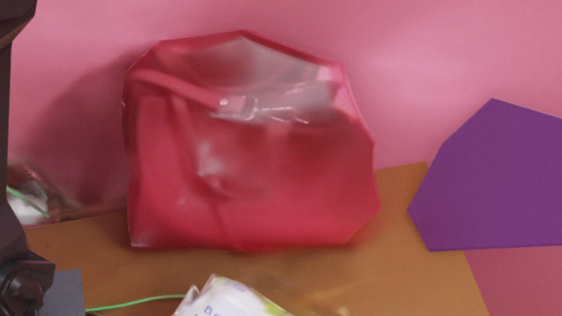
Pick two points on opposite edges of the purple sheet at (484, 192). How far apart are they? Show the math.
Real span ~ 14.8 cm
Edge pixels: (484, 104), (484, 249)
Span in pixels = 249 - 104 = 145 px
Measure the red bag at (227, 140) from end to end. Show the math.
Real span ~ 24.7 cm
Edge pixels: (124, 147), (370, 131)
Span in pixels = sqrt((370 - 124)**2 + (147 - 131)**2) = 247 px
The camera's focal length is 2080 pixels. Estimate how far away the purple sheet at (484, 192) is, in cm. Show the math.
Distance = focal length * real span / span in pixels = 2080 * 14.8 / 145 = 212.3 cm
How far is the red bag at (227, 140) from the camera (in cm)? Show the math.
Distance = focal length * real span / span in pixels = 2080 * 24.7 / 247 = 208.0 cm
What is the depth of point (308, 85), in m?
1.992
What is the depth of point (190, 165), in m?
1.998
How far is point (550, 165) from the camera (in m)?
2.084
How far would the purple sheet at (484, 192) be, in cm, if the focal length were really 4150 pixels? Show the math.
Distance = focal length * real span / span in pixels = 4150 * 14.8 / 145 = 423.6 cm
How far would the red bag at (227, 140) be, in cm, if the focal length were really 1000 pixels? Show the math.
Distance = focal length * real span / span in pixels = 1000 * 24.7 / 247 = 100.0 cm
